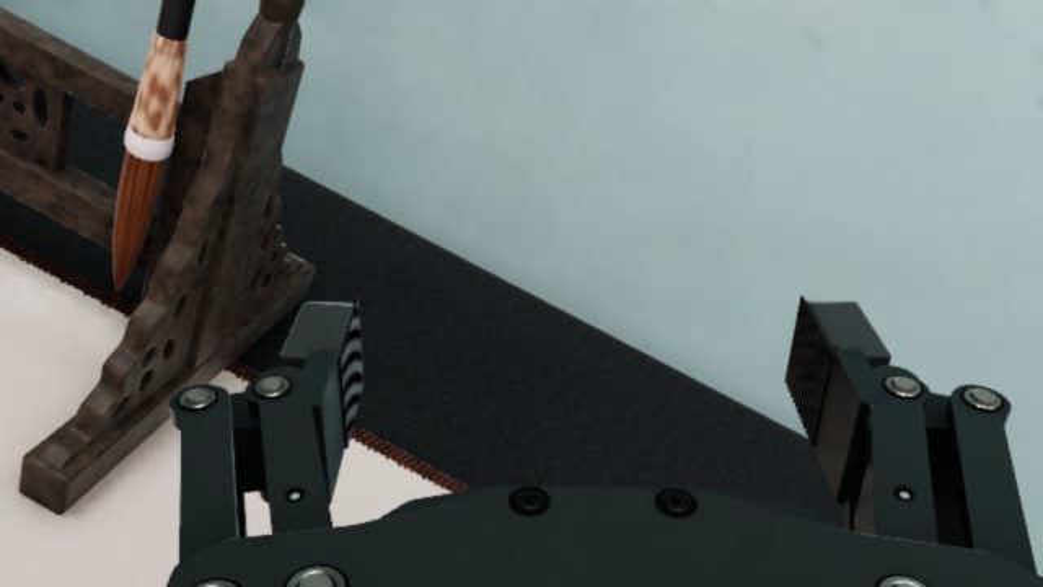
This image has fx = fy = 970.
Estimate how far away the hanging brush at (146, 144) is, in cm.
25.7
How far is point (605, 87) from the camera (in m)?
0.451
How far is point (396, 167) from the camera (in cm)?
50.2
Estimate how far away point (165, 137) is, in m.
0.282
